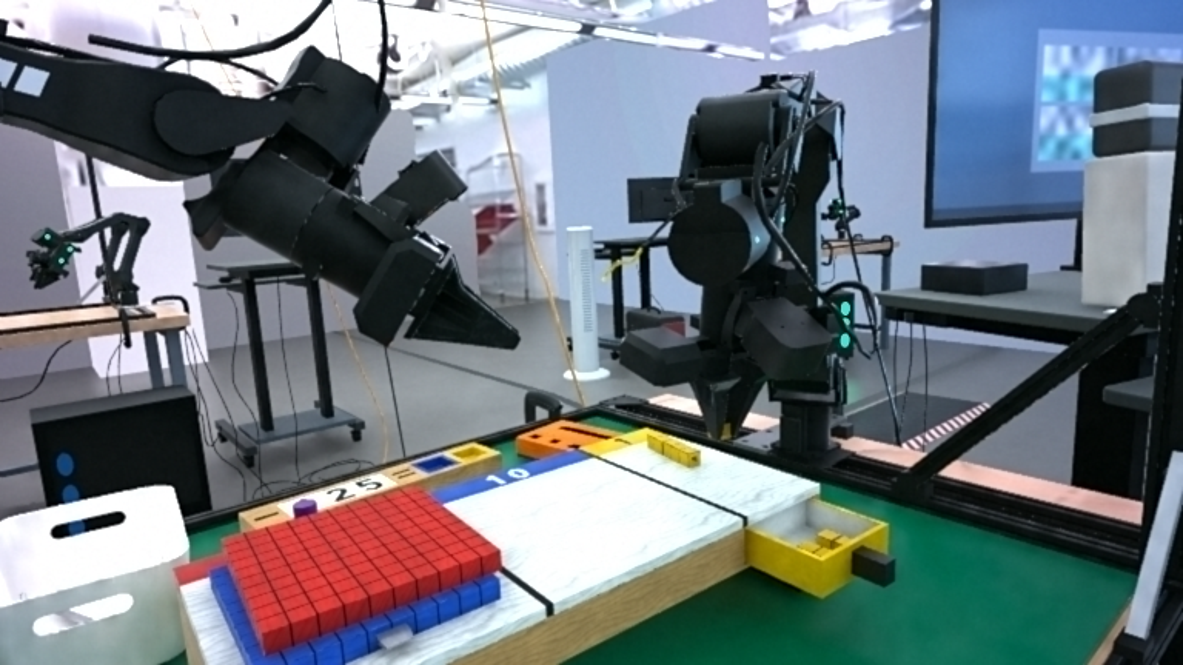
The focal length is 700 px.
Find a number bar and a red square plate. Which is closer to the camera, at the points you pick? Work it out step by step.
Number bar: pixel (367, 482), depth ≈ 76.0 cm
Red square plate: pixel (348, 559), depth ≈ 43.9 cm
Compare the depths: 43.9 < 76.0
Closer: red square plate
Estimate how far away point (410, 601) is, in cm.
41.1
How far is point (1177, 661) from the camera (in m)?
1.30
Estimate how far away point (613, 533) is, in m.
0.52
